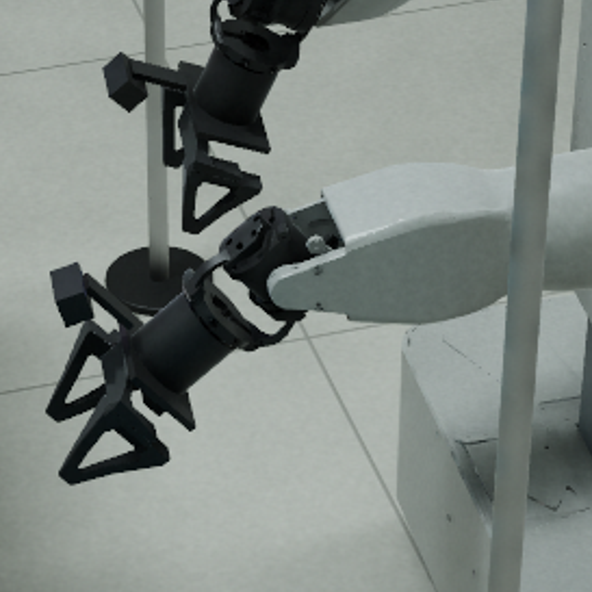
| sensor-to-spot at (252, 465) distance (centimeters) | 331 |
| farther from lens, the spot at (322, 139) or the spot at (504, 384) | spot at (322, 139) |
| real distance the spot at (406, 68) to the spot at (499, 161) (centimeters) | 22 |
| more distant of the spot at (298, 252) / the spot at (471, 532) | spot at (471, 532) |
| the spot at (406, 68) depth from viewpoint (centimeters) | 392 |
